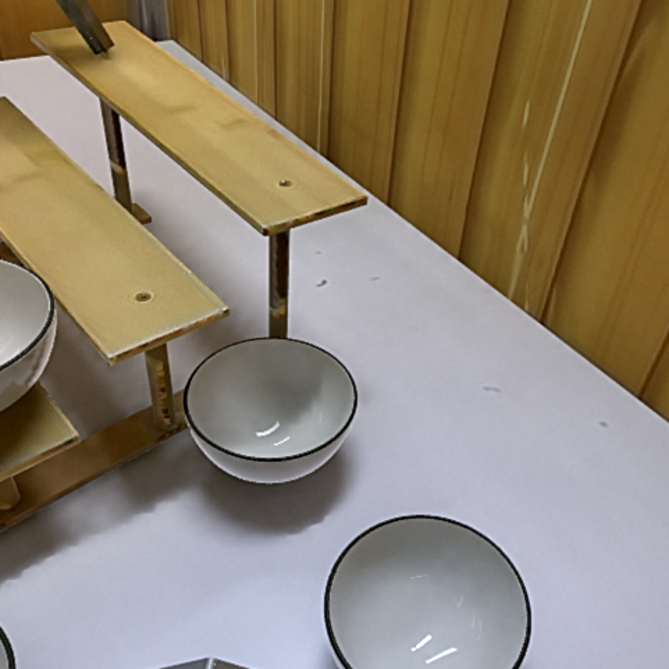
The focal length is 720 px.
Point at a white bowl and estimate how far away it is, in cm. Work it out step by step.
Pixel: (459, 625)
Edges: (332, 656), (519, 574)
Size in pixels = √((519 − 332)² + (656 − 574)²) = 204 px
True size ≈ 11.5 cm
Distance = focal length × true size ÷ size in pixels = 720 × 11.5 ÷ 204 = 40.6 cm
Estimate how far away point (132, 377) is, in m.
0.559
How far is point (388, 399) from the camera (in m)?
0.583
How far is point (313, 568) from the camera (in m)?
0.464
